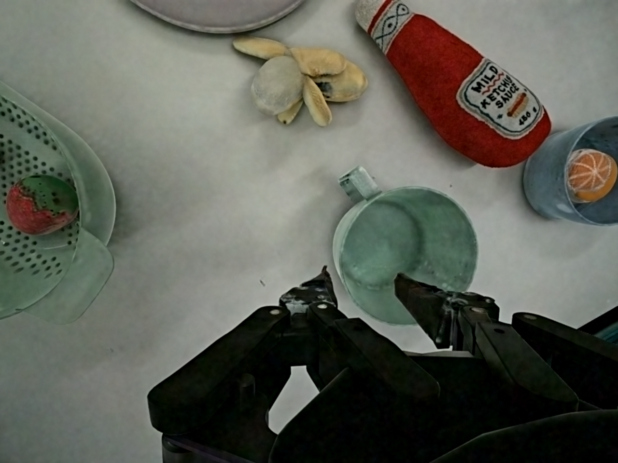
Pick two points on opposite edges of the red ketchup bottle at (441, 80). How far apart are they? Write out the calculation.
True span ≈ 22.2 cm
Edges: (355, 14), (534, 152)
Apparent span = √((534 - 355)² + (152 - 14)²) = 226 px
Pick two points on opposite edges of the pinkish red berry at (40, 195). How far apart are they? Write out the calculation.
True span ≈ 5.6 cm
Edges: (36, 174), (48, 233)
Apparent span = √((48 - 36)² + (233 - 174)²) = 60 px
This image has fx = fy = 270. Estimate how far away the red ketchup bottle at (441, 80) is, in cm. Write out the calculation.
Distance from the camera = focal length · true span / apparent span = 270 · 22.2 / 226 = 26.5 cm
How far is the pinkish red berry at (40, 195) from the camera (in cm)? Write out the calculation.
Distance from the camera = focal length · true span / apparent span = 270 · 5.6 / 60 = 25.2 cm
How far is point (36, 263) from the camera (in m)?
0.28
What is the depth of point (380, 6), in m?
0.26
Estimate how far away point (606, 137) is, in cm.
31.3
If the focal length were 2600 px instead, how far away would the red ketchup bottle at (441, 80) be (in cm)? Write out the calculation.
Distance from the camera = focal length · true span / apparent span = 2600 · 22.2 / 226 = 255.4 cm
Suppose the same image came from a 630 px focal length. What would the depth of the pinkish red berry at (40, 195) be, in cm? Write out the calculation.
Distance from the camera = focal length · true span / apparent span = 630 · 5.6 / 60 = 58.8 cm
